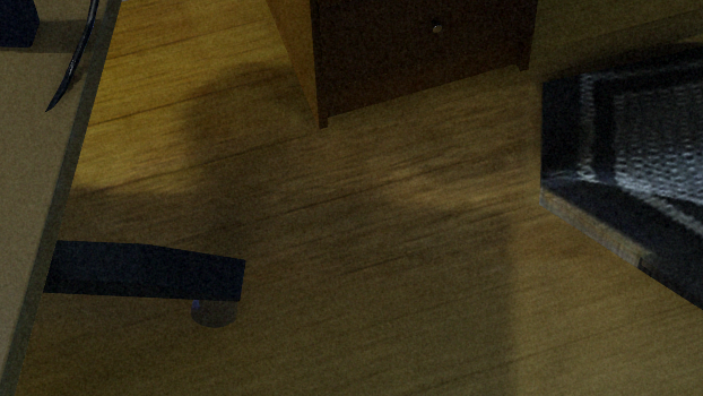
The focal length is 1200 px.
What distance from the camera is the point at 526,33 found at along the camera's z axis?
6.244ft

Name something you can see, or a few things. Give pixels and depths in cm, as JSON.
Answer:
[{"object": "cabinet bottom drawer", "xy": [452, 28], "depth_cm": 183.9}]

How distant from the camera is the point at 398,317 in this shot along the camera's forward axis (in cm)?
170.5

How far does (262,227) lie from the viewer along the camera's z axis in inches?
71.17

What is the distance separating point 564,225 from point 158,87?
0.70 m

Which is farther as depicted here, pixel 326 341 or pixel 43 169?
pixel 326 341

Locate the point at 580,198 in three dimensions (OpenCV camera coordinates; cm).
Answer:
(34.2, 0.1, 178.5)

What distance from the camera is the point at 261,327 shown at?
170.2 cm

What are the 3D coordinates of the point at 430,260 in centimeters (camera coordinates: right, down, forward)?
(11.6, 9.2, 176.3)

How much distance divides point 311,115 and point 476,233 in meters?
0.35

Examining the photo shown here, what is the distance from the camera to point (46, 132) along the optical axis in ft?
2.66

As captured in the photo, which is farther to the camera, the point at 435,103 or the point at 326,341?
the point at 435,103

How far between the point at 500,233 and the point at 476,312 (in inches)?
5.69

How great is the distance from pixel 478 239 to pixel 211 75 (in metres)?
0.55

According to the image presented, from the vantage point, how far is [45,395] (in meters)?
1.65

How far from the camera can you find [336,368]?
165.9 cm

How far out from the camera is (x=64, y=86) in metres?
0.83

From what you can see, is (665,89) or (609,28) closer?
(665,89)
